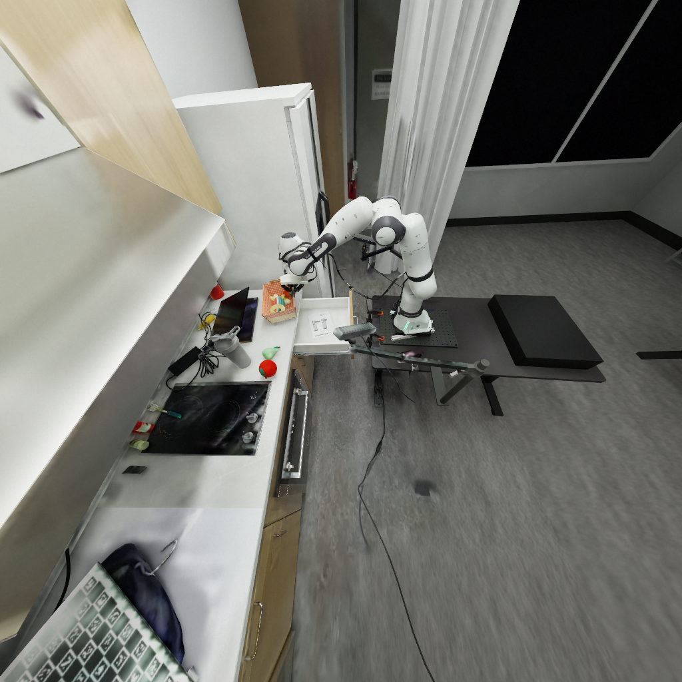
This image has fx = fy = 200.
If I'm looking through this camera, how far away is the cabinet door located at [286, 549]?
Options: 208.0 centimetres | 97.9 centimetres | 46.1 centimetres | 441.8 centimetres
Answer: 97.9 centimetres
I need to know if the black electronic equipment located at [189, 357] is closer than 220 centimetres to the camera.
Options: No | Yes
Answer: Yes
depth from camera for the oven door located at [304, 425]
Options: 55.7 centimetres | 111.9 centimetres | 13.8 centimetres | 27.7 centimetres
Answer: 111.9 centimetres
With the spot at [74, 501] as zero, what's the depth of the spot at [289, 599]?
Options: 122.7 centimetres | 200.3 centimetres | 327.1 centimetres | 75.1 centimetres
Answer: 75.1 centimetres
How much distance separates the camera from the light grey panel located at [310, 187]?
Options: 96.1 centimetres | 51.9 centimetres
Answer: 96.1 centimetres
Which is farther out, the spot at [180, 622] or the spot at [67, 409]?
Options: the spot at [180, 622] | the spot at [67, 409]
Answer: the spot at [180, 622]
